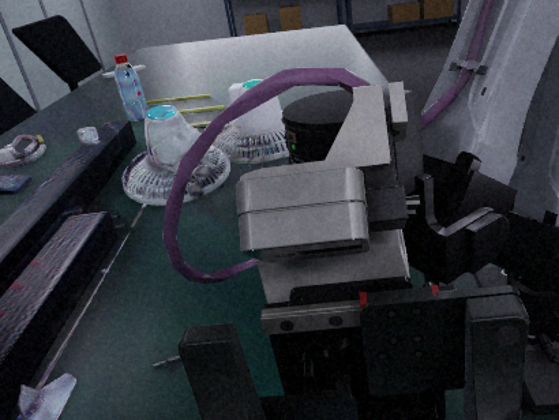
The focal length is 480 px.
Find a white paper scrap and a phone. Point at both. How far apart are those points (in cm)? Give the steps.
White paper scrap: at (45, 405), depth: about 48.9 cm
Phone: at (15, 184), depth: about 104.6 cm
Gap across the image: about 49.5 cm
Depth gap = 104.6 - 48.9 = 55.7 cm
Distance = sqrt(gap across the image^2 + depth gap^2) = sqrt(49.5^2 + 55.7^2) = 74.5 cm
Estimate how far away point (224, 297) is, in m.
0.631
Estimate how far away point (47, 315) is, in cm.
57.6
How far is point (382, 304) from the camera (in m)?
0.180
